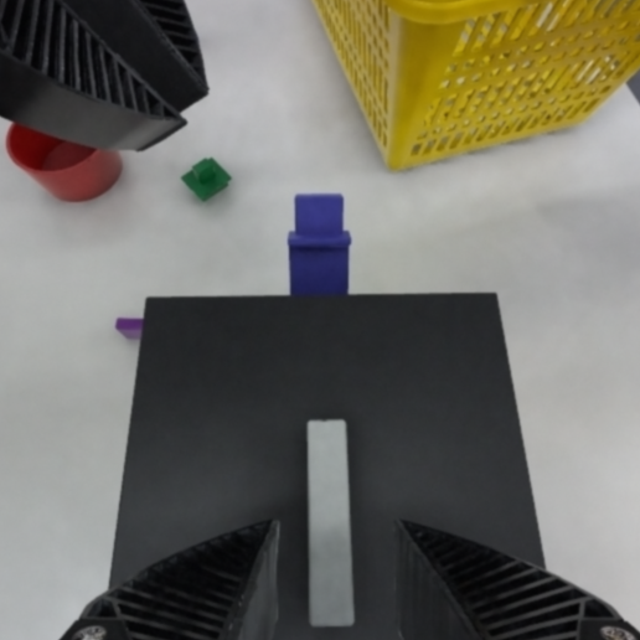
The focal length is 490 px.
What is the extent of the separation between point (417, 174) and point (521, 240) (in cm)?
10.3

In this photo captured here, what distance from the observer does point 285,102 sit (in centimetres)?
44.5

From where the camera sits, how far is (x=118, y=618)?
82 millimetres

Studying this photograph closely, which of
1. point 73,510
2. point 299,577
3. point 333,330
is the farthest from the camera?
point 73,510

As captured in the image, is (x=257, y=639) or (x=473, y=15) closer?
(x=257, y=639)

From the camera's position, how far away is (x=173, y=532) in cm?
15.7

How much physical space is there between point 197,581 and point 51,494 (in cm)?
28.0

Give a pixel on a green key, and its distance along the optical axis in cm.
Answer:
(217, 179), 39.6 cm

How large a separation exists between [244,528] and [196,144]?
38.0cm

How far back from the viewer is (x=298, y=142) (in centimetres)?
42.8

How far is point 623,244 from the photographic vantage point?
15.58 inches

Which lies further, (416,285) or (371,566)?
(416,285)

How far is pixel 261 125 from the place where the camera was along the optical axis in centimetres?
43.4

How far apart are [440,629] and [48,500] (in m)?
0.309

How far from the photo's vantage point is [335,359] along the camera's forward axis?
17.9cm

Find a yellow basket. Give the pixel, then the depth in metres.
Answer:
(347, 6), 0.367 metres

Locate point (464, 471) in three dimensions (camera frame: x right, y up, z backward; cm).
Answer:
(4.8, -5.0, -16.6)

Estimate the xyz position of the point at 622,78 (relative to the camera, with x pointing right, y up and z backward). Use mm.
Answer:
(235, 188, -376)

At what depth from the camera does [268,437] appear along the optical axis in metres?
0.168
